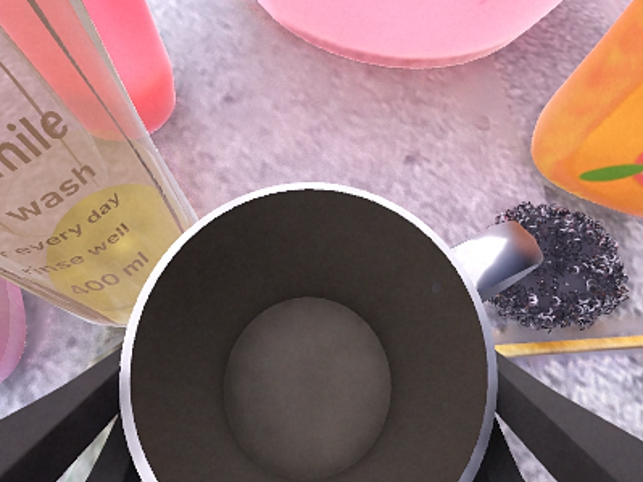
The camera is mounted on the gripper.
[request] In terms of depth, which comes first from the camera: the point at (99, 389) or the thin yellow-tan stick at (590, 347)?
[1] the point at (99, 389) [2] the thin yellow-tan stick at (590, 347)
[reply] [1] the point at (99, 389)
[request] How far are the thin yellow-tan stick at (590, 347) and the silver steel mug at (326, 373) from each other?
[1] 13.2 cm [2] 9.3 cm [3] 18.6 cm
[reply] [1] 13.2 cm
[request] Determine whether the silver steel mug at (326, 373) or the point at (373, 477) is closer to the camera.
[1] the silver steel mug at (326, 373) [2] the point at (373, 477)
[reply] [2] the point at (373, 477)
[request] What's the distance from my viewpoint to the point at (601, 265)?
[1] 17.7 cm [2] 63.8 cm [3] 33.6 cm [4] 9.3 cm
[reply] [1] 17.7 cm
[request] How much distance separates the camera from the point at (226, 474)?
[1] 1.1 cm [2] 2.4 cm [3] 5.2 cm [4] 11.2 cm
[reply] [4] 11.2 cm
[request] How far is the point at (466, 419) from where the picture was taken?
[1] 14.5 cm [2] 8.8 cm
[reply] [2] 8.8 cm
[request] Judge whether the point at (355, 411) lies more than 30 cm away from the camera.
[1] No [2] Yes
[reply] [1] No
